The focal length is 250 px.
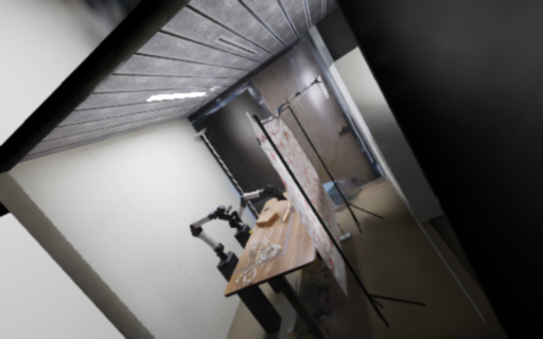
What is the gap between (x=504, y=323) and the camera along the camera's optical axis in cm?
137.5

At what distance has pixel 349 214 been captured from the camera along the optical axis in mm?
3517

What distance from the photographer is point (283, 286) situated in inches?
66.49

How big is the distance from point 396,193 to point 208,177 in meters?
2.70

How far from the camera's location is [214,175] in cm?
410.4

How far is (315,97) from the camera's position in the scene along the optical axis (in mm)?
3762

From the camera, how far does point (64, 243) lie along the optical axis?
6.101ft

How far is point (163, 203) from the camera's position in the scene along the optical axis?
113.12 inches

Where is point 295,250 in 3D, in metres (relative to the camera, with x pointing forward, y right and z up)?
(1.760, 0.167, -0.568)

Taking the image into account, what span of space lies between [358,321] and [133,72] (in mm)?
2467

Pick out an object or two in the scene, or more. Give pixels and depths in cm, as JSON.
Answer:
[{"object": "brown box", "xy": [267, 218], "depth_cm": 240.7}]

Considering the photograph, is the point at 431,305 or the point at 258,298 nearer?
the point at 431,305

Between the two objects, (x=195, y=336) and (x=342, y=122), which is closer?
(x=195, y=336)

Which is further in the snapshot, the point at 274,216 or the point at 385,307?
the point at 274,216

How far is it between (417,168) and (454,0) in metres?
1.74

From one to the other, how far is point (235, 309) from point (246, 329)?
43.0 centimetres

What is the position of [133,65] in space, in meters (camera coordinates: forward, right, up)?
(1.526, -0.841, 0.635)

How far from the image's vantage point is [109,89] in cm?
163.8
